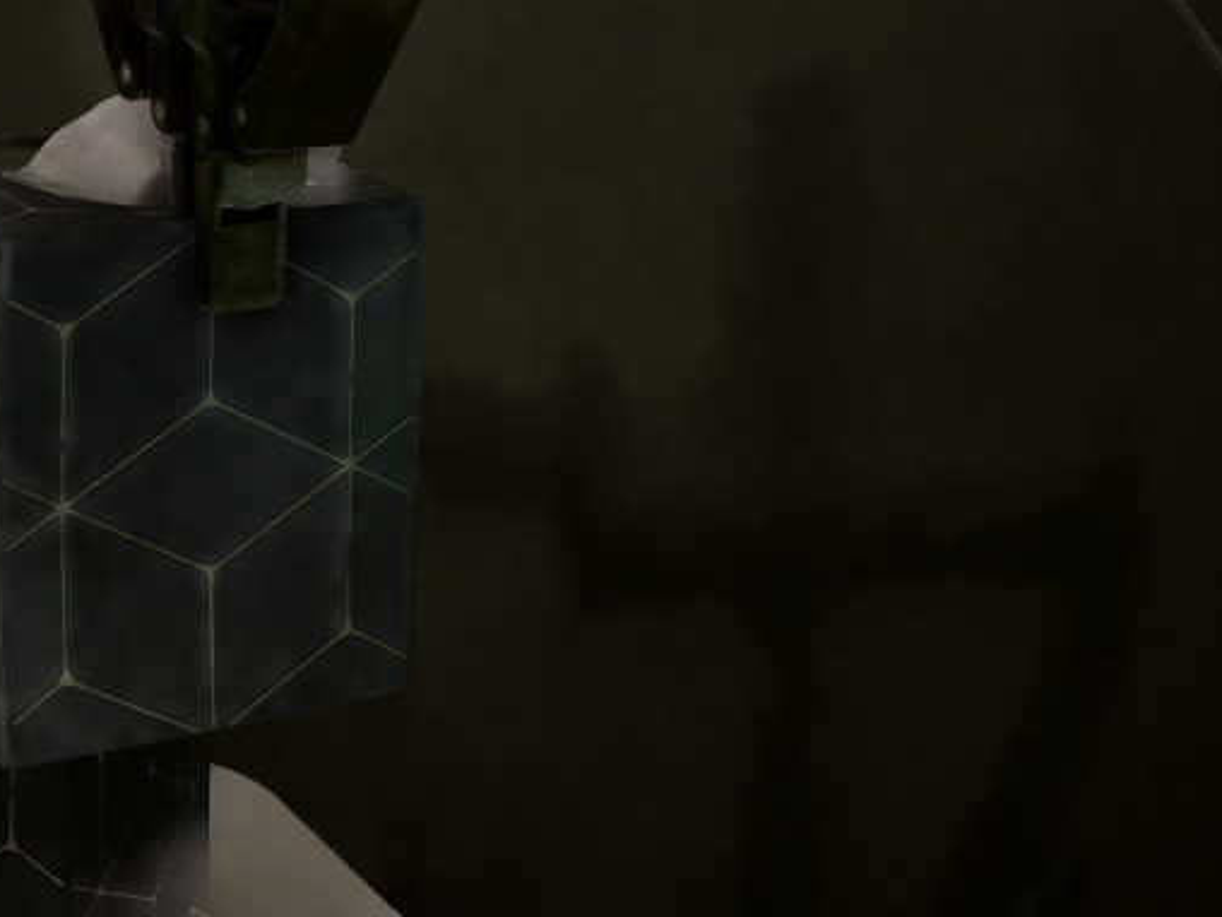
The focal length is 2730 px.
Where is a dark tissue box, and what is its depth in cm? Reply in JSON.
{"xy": [184, 456], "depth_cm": 65.4}
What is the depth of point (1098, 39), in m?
1.252
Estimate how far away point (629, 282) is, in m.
1.173
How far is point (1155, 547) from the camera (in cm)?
132.8
